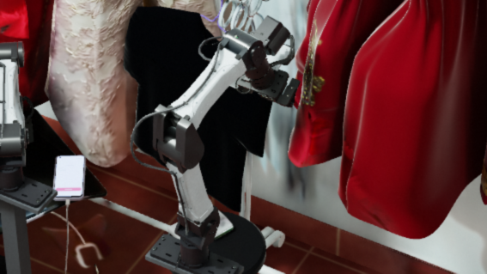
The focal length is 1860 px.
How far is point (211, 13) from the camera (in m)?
4.63
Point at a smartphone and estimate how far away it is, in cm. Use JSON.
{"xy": [74, 180], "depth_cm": 471.5}
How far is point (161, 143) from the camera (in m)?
3.89
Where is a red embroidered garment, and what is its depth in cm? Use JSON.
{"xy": [363, 60], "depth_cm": 402.7}
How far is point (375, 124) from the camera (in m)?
4.04
